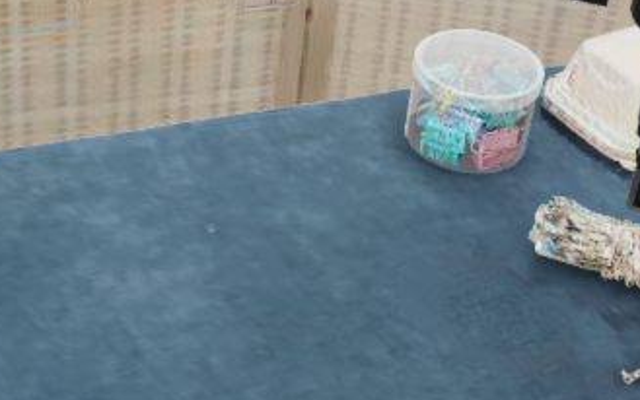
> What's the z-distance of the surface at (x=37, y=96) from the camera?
About 171 centimeters
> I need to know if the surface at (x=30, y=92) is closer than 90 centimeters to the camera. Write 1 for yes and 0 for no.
0
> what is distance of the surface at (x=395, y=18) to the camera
About 177 centimeters
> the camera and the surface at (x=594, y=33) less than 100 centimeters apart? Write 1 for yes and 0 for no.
0
